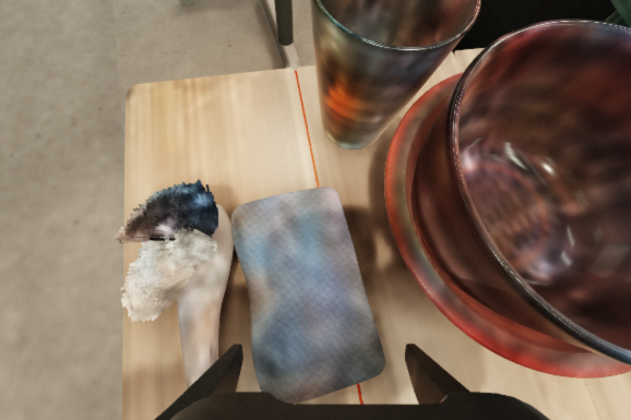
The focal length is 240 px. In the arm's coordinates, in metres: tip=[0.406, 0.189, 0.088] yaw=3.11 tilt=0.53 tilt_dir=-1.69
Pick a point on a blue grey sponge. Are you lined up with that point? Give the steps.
Blue grey sponge: pixel (297, 286)
Where the gripper would land: (323, 349)
Error right in the picture ≈ -0.015 m
Error up in the picture ≈ 0.033 m
Picture right, in the arm's axes = (cos(yaw), sin(yaw)) = (cos(3.11), sin(3.11)) = (-1.000, 0.032)
Picture up, in the arm's axes = (-sin(yaw), cos(yaw)) = (-0.032, -1.000)
Move = error right · picture right + error up · picture up = -0.015 · (-1.000, 0.032) + 0.033 · (-0.032, -1.000) = (0.014, -0.033) m
Target = tip + move = (0.406, 0.189) + (0.014, -0.033) = (0.420, 0.156) m
Length of the move = √(0.014² + (-0.033)²) = 0.036 m
Lined up (within 0.02 m)? 0.036 ≥ 0.02, so no
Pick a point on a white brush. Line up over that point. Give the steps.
White brush: pixel (186, 222)
Where the gripper would land: (323, 349)
Error right in the picture ≈ -0.076 m
Error up in the picture ≈ 0.067 m
Picture right, in the arm's axes = (cos(yaw), sin(yaw)) = (cos(3.11), sin(3.11)) = (-1.000, 0.032)
Picture up, in the arm's axes = (-sin(yaw), cos(yaw)) = (-0.032, -1.000)
Move = error right · picture right + error up · picture up = -0.076 · (-1.000, 0.032) + 0.067 · (-0.032, -1.000) = (0.074, -0.069) m
Target = tip + move = (0.406, 0.189) + (0.074, -0.069) = (0.480, 0.120) m
Length of the move = √(0.074² + (-0.069)²) = 0.101 m
Already lined up (within 0.02 m)? 0.101 ≥ 0.02, so no
